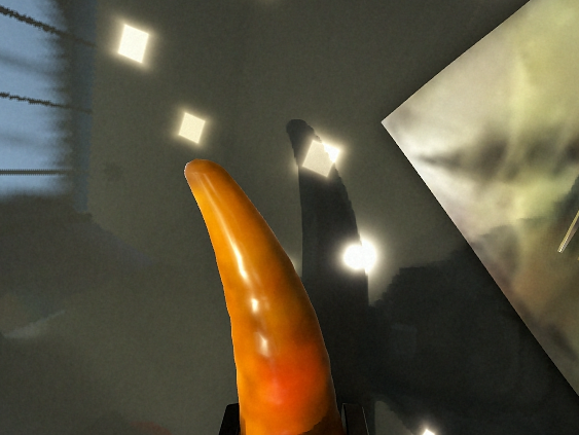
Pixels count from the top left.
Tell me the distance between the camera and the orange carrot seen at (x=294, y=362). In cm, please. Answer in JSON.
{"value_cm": 8.2}
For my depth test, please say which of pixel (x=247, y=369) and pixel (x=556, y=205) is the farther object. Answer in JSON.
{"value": "pixel (x=556, y=205)"}
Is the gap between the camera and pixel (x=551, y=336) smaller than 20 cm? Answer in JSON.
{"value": true}
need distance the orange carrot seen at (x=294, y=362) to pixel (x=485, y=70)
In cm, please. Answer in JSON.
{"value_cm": 10.6}
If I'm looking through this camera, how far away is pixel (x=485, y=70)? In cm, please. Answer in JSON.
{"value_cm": 10.5}
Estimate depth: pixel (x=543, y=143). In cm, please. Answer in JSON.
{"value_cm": 10.3}
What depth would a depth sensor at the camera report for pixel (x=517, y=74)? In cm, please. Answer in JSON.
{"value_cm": 10.3}
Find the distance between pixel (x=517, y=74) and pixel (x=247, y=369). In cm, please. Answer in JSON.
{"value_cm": 11.9}
